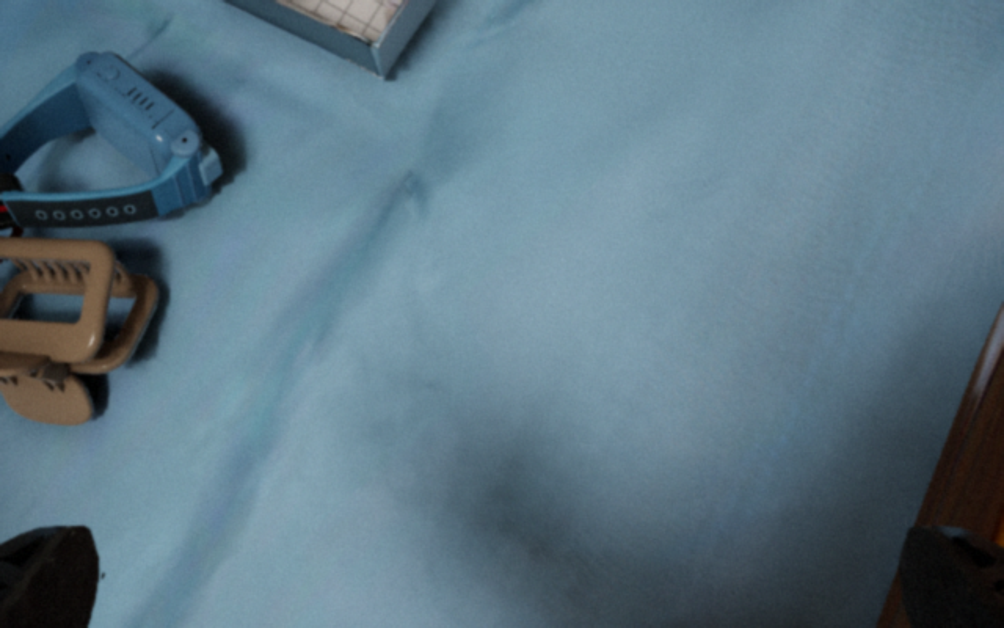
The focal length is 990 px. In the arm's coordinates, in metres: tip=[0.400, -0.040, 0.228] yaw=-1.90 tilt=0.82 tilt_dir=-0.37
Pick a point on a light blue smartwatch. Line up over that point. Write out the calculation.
Light blue smartwatch: pixel (80, 91)
Going straight down, the gripper lands at: (478, 480)
Gap right in the picture ≈ -0.129 m
Gap up in the picture ≈ 0.123 m
Picture right, in the arm's axes = (cos(yaw), sin(yaw)) = (cos(-1.90), sin(-1.90)) = (-0.323, -0.946)
Picture up, in the arm's axes = (-sin(yaw), cos(yaw)) = (0.946, -0.323)
Move = gap right · picture right + gap up · picture up = -0.129 · (-0.323, -0.946) + 0.123 · (0.946, -0.323) = (0.158, 0.082) m
Target = tip + move = (0.400, -0.040) + (0.158, 0.082) = (0.558, 0.042) m
Length of the move = √(0.158² + 0.082²) = 0.178 m
Lined up before moving (within 0.02 m)? 0.178 ≥ 0.02, so no
